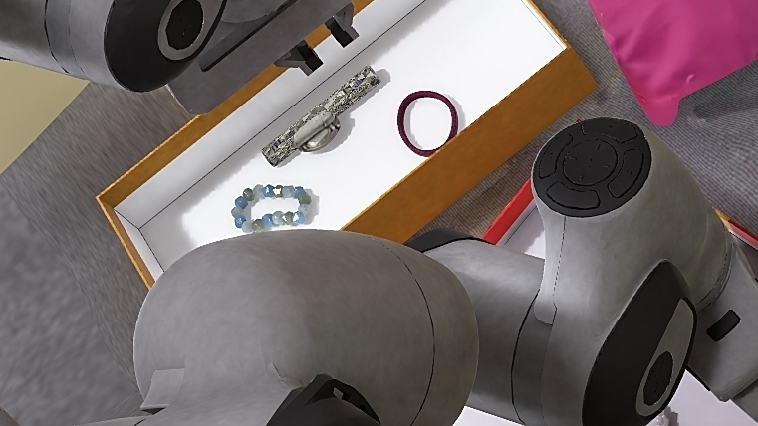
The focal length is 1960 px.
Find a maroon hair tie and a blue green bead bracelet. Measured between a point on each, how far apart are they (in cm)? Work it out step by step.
Maroon hair tie: pixel (411, 96), depth ≈ 154.0 cm
Blue green bead bracelet: pixel (273, 190), depth ≈ 154.3 cm
Gap in the image plane ≈ 13.2 cm
Depth gap = 154.3 − 154.0 = 0.3 cm
Straight-line distance = √(gap in the image plane² + depth gap²) = √(13.2² + 0.3²) = 13.2 cm
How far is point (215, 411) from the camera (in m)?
0.774
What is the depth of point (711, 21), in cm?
141.9
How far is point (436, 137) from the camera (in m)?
1.521
